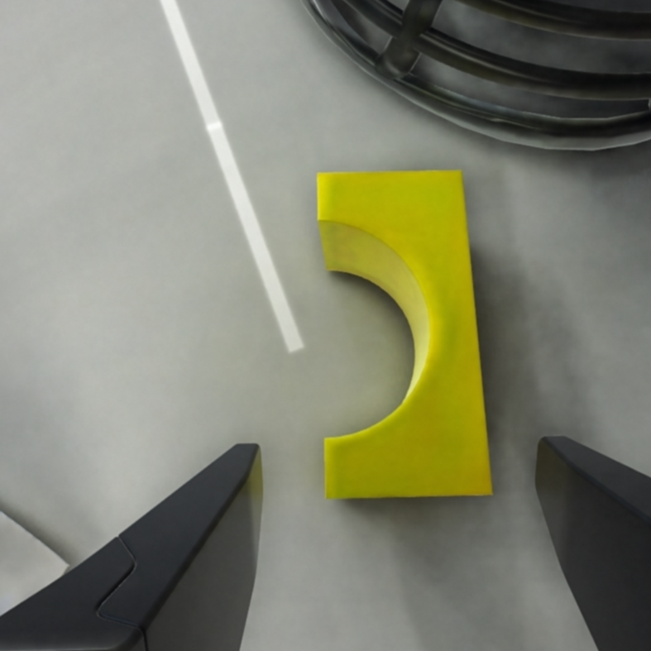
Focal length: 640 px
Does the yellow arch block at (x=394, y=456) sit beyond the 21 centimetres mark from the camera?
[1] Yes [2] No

2

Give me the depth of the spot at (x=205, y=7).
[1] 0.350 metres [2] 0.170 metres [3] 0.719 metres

2

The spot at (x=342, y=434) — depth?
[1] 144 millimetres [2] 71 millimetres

1

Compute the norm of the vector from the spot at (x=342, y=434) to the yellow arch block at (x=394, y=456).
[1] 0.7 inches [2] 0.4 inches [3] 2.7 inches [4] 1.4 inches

4

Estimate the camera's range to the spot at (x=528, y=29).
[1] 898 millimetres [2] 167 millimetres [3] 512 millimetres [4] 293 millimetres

2

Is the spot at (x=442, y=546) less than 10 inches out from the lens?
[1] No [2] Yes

2

